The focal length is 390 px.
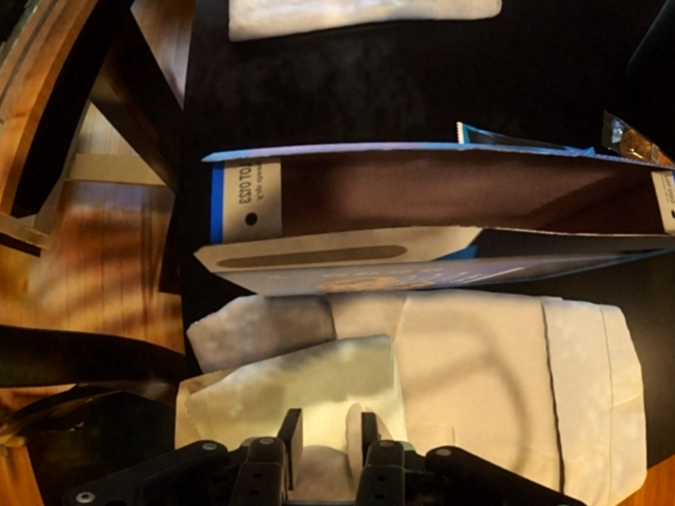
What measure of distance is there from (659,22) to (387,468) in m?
0.43

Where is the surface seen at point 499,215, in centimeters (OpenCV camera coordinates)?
(10.3, -2.4, 23.6)

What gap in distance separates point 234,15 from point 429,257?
281mm

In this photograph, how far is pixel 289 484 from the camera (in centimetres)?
12.6

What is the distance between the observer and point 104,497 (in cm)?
7.4

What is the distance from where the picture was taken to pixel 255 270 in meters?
0.11

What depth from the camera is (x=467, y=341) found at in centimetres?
23.7

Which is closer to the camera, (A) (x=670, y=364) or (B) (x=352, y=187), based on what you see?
(B) (x=352, y=187)

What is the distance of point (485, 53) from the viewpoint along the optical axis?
0.31 meters

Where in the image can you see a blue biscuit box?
(412, 208)

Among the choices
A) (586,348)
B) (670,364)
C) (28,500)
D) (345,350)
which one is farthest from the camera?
(28,500)

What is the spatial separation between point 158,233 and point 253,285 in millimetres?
979

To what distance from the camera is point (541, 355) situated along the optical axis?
0.24 m

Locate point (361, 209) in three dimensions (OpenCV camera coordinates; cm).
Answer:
(1.3, -2.4, 21.7)

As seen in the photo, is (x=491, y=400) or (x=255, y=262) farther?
(x=491, y=400)

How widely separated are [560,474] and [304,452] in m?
0.18

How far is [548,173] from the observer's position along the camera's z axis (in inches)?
6.33

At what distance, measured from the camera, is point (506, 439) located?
0.726 ft
